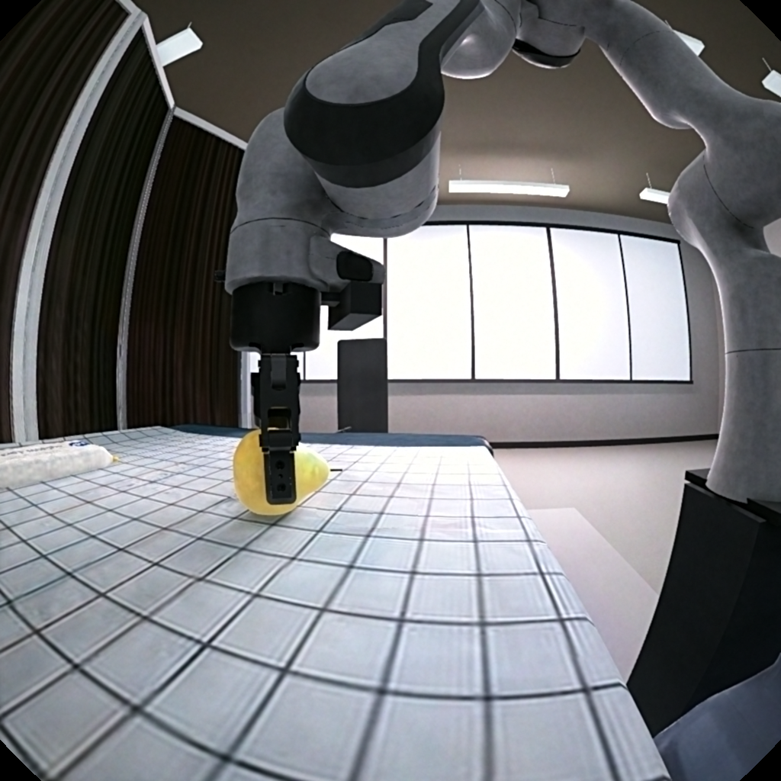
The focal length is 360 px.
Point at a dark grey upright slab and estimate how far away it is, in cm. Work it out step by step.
Position in the image: (361, 403)
Edges: (337, 385), (388, 385)
Size in pixels = 388 - 337 = 51 px
Physical size ≈ 21.8 cm
Depth = focal length * physical size / size in pixels = 360 * 21.8 / 51 = 153.9 cm
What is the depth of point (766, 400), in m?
0.20
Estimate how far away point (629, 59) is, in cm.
22.5
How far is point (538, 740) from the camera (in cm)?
6.7
